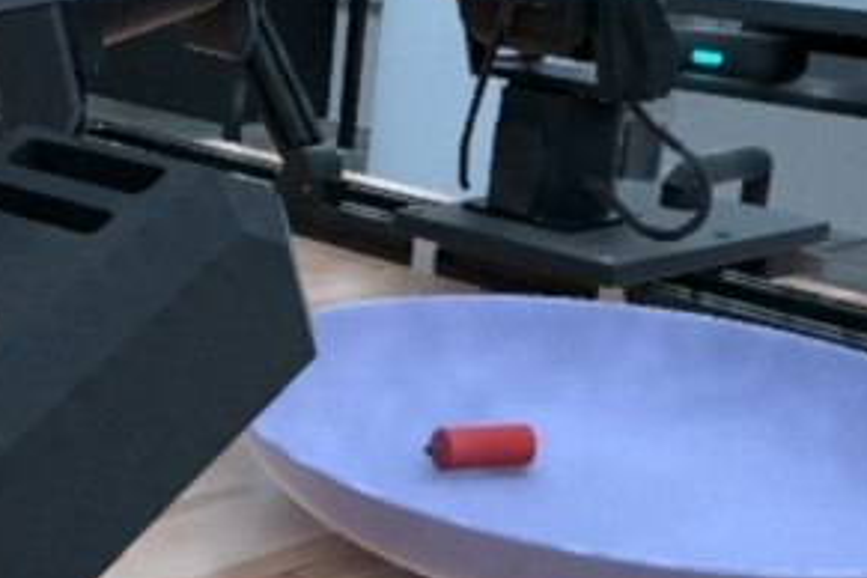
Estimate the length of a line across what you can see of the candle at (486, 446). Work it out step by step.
Actual span ≈ 3.7 cm
Edges: (423, 450), (536, 444)
Span in the image = √((536 - 423)² + (450 - 444)²) = 113 px
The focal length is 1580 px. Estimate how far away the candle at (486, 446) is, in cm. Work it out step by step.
Distance from the camera = focal length · actual span / span in the image = 1580 · 3.7 / 113 = 51.7 cm
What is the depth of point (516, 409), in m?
0.564
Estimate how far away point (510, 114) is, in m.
0.730
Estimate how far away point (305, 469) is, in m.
0.405
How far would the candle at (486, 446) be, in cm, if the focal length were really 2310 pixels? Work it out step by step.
Distance from the camera = focal length · actual span / span in the image = 2310 · 3.7 / 113 = 75.6 cm
